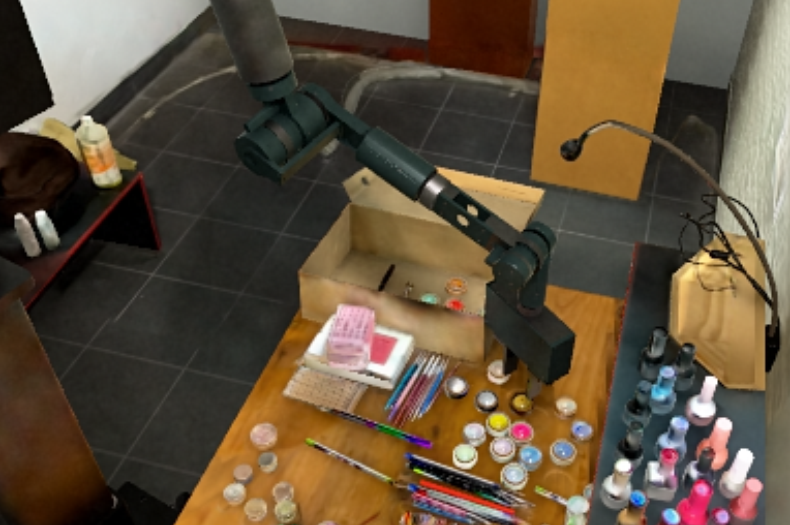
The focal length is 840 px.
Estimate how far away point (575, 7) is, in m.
2.612
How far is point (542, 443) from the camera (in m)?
1.286
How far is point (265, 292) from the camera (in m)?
2.587
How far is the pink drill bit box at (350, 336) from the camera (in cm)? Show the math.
Real size ≈ 6.9 cm
Edge pixels: (329, 334), (372, 339)
Size in the image = sqrt((372 - 329)^2 + (339 - 334)^2) = 43 px
Distance = focal length * real size / size in the image = 840 * 6.9 / 43 = 134.8 cm
